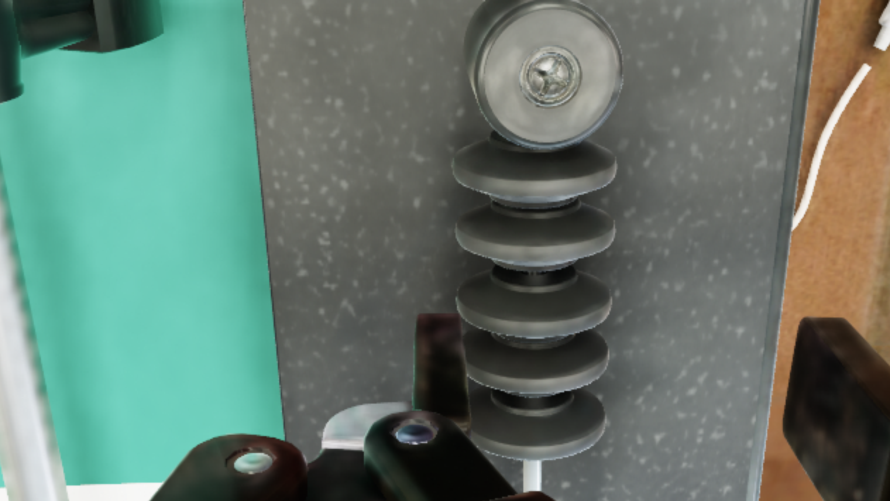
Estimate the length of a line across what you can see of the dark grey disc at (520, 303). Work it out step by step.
Real span ≈ 3.0 cm
Edge pixels: (457, 302), (610, 305)
Apparent span = √((610 − 457)² + (305 − 302)²) = 153 px
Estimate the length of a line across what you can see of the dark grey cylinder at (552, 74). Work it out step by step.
Real span ≈ 2.7 cm
Edge pixels: (468, 74), (623, 74)
Apparent span = 623 − 468 = 155 px
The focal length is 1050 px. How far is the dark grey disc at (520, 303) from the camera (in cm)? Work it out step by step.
Depth = focal length × real span / apparent span = 1050 × 3.0 / 153 = 20.6 cm
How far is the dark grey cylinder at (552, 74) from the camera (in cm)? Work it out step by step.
Depth = focal length × real span / apparent span = 1050 × 2.7 / 155 = 18.3 cm
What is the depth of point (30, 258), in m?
0.349
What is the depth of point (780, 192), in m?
0.227
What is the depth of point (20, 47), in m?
0.252
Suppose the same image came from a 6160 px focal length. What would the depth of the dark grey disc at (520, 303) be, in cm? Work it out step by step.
Depth = focal length × real span / apparent span = 6160 × 3.0 / 153 = 120.8 cm
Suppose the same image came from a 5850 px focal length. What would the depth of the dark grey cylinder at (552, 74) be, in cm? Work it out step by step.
Depth = focal length × real span / apparent span = 5850 × 2.7 / 155 = 101.9 cm
